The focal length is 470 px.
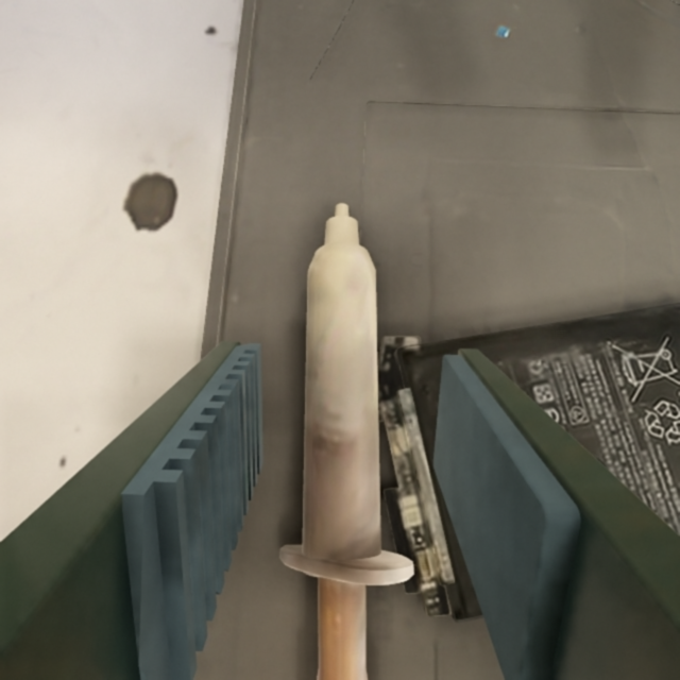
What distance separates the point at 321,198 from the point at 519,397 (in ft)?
0.309

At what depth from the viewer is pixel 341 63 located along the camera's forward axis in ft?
0.492

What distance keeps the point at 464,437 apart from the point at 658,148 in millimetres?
130

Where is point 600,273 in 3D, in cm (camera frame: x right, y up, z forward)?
(7.3, 1.9, 13.3)

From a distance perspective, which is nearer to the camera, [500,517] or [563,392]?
[500,517]

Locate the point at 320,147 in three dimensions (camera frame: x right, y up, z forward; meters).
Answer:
(-0.006, 0.058, 0.142)

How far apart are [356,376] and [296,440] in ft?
0.087

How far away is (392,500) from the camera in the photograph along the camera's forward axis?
0.376ft

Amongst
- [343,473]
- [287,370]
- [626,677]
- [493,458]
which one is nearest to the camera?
[626,677]

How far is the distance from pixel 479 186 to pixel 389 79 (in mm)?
46

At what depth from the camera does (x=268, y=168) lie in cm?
14.0

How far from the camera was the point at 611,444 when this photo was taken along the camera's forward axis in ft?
0.375

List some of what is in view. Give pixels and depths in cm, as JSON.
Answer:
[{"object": "pale syringe", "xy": [345, 524], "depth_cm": 9.8}]

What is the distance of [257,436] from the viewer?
0.085 meters

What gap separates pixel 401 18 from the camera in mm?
154

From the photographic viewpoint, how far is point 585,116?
14.6 centimetres

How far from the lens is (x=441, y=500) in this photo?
111 mm

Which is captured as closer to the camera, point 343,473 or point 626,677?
point 626,677
